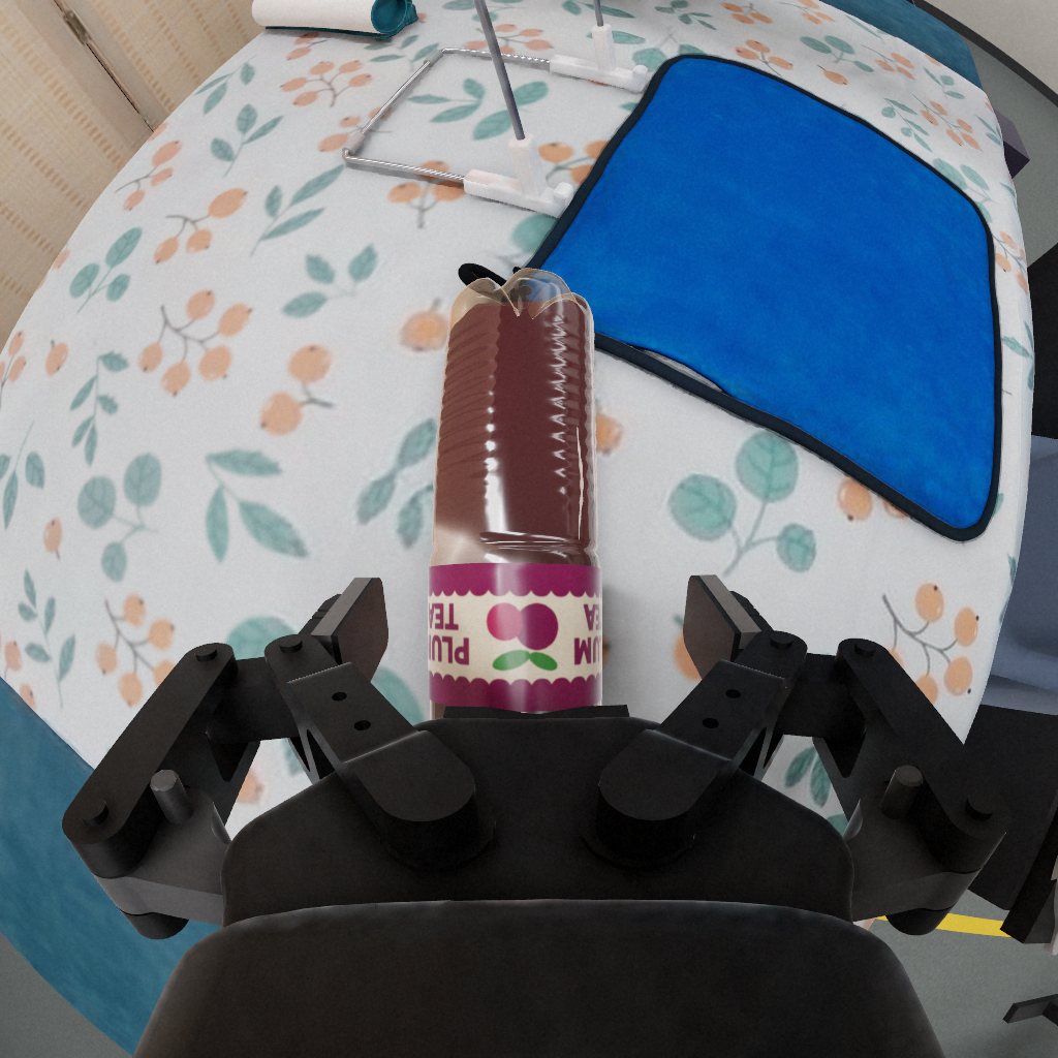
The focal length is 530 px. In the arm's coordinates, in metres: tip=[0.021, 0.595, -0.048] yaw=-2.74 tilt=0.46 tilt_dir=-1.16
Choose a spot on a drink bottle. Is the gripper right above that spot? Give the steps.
Drink bottle: at (523, 447)
Where the gripper would land: (535, 601)
Offset right in the image ≈ -0.003 m
Offset up in the image ≈ 0.049 m
Image right, in the arm's axes = (cos(yaw), sin(yaw)) = (cos(-2.74), sin(-2.74)) = (-0.920, -0.391)
Image up, in the arm's axes = (-sin(yaw), cos(yaw)) = (0.391, -0.920)
Move = offset right × image right + offset up × image up = -0.003 × (-0.920, -0.391) + 0.049 × (0.391, -0.920) = (0.022, -0.044) m
Goal = tip + move = (0.021, 0.595) + (0.022, -0.044) = (0.043, 0.551) m
Length of the move = √(0.022² + (-0.044)²) = 0.049 m
Lined up (within 0.02 m)? 0.049 ≥ 0.02, so no
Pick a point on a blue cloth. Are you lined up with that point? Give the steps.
Blue cloth: at (786, 312)
Where the gripper would land: (535, 601)
Offset right in the image ≈ 0.133 m
Offset up in the image ≈ 0.145 m
Image right, in the arm's axes = (cos(yaw), sin(yaw)) = (cos(-2.74), sin(-2.74)) = (-0.920, -0.391)
Image up, in the arm's axes = (-sin(yaw), cos(yaw)) = (0.391, -0.920)
Move = offset right × image right + offset up × image up = 0.133 × (-0.920, -0.391) + 0.145 × (0.391, -0.920) = (-0.066, -0.185) m
Goal = tip + move = (0.021, 0.595) + (-0.066, -0.185) = (-0.045, 0.410) m
Length of the move = √((-0.066)² + (-0.185)²) = 0.196 m
Lined up (within 0.02 m)? 0.196 ≥ 0.02, so no
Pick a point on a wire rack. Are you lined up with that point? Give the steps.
Wire rack: at (550, 198)
Where the gripper would land: (535, 601)
Offset right in the image ≈ 0.009 m
Offset up in the image ≈ 0.206 m
Image right, in the arm's axes = (cos(yaw), sin(yaw)) = (cos(-2.74), sin(-2.74)) = (-0.920, -0.391)
Image up, in the arm's axes = (-sin(yaw), cos(yaw)) = (0.391, -0.920)
Move = offset right × image right + offset up × image up = 0.009 × (-0.920, -0.391) + 0.206 × (0.391, -0.920) = (0.072, -0.193) m
Goal = tip + move = (0.021, 0.595) + (0.072, -0.193) = (0.093, 0.402) m
Length of the move = √(0.072² + (-0.193)²) = 0.206 m
Lined up (within 0.02 m)? 0.206 ≥ 0.02, so no
